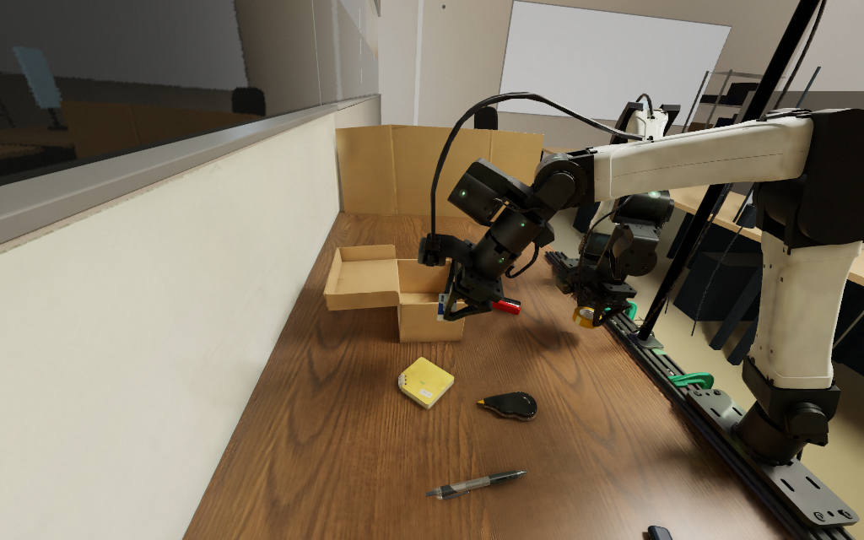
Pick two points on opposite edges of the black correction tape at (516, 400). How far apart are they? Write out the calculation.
Physical size ~ 8.8 cm
Edges: (483, 398), (537, 408)
Size in the image = sqrt((537 - 483)**2 + (408 - 398)**2) = 55 px
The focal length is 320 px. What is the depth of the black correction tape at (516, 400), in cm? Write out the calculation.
Distance from the camera = focal length * physical size / size in the image = 320 * 8.8 / 55 = 51.2 cm
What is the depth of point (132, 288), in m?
0.29
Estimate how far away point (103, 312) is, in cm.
26.2
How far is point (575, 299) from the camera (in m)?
0.88
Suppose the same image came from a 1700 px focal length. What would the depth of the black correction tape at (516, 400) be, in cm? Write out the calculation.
Distance from the camera = focal length * physical size / size in the image = 1700 * 8.8 / 55 = 272.0 cm
